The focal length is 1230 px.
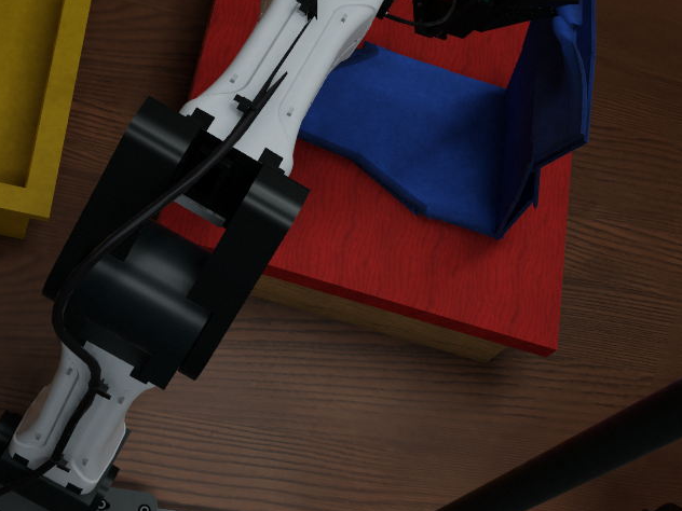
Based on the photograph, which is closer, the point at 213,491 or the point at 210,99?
the point at 210,99

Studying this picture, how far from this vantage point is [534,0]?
86.4cm

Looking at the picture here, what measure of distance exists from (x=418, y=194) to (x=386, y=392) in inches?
7.27

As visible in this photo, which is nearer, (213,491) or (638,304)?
(213,491)

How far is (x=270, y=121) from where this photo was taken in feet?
2.026

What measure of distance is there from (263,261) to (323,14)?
165 millimetres

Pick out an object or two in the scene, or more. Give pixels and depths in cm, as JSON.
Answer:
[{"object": "shirt", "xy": [544, 108], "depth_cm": 95.2}]

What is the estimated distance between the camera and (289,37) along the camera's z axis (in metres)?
0.659

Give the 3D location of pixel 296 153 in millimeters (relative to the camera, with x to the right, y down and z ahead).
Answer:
(-39, -88, 1058)

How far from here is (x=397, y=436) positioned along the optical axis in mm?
1101

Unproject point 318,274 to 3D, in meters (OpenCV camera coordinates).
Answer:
(-0.018, 0.016, 1.018)

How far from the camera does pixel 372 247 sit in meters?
1.046

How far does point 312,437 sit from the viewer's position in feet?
3.520

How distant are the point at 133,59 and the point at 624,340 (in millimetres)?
554

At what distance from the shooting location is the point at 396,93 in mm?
1109

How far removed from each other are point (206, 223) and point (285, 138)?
0.396 meters

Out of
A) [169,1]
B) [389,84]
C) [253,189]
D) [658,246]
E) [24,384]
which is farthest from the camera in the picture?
[658,246]

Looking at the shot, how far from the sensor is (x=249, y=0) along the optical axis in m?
1.107
